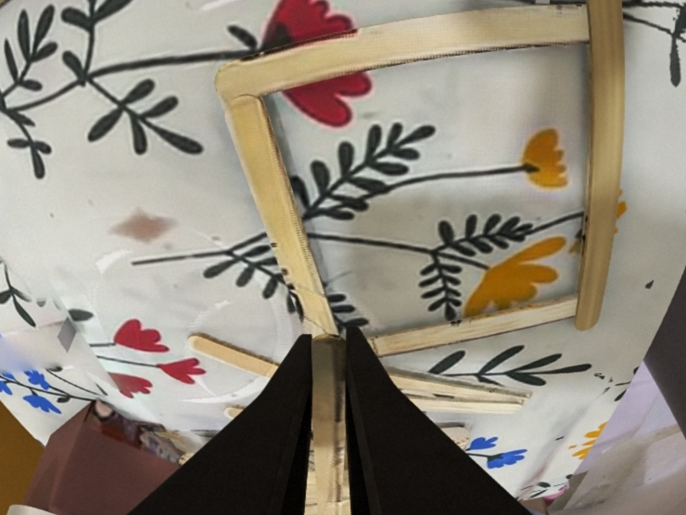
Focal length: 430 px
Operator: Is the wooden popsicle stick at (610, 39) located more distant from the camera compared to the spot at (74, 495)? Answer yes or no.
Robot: No.
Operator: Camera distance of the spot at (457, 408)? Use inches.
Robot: 7.5
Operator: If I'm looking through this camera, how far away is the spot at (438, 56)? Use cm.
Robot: 10.4
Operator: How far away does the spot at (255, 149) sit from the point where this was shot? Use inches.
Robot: 4.6
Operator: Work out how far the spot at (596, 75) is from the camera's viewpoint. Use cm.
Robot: 10.2
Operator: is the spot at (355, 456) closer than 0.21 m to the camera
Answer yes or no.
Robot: Yes.
